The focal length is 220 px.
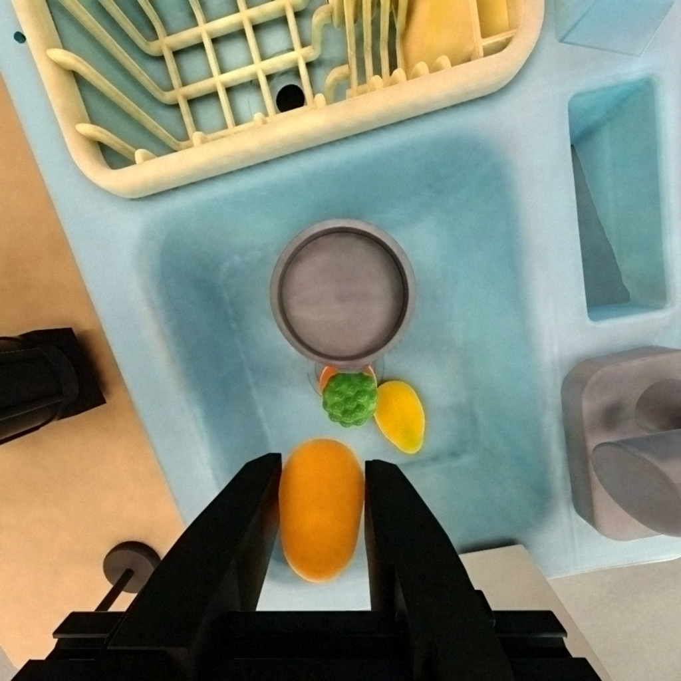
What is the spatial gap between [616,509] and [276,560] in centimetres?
17.7

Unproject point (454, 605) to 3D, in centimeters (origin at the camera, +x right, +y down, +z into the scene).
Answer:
(2.0, 4.7, 4.0)

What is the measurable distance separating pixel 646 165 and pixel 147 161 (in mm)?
207

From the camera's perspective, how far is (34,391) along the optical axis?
0.187 metres

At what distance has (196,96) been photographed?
0.438ft

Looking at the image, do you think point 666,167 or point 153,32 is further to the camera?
point 153,32

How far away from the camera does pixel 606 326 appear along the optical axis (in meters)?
0.100

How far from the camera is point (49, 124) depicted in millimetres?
94

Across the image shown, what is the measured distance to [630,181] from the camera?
0.101 metres

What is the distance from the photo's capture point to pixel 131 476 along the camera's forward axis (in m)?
0.270

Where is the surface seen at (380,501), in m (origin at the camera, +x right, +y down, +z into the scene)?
(0.011, 0.045, 0.062)

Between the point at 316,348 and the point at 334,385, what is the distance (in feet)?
0.084

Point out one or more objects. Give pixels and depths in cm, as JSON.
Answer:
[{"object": "yellow dish rack", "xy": [485, 36], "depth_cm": 9.3}, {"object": "orange yellow toy food", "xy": [330, 515], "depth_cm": 6.0}]

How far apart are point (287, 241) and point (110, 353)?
256 mm

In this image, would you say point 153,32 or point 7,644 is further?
point 7,644

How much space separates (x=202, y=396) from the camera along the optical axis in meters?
0.118

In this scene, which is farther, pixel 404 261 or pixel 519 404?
pixel 519 404

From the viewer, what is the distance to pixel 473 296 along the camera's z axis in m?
0.134
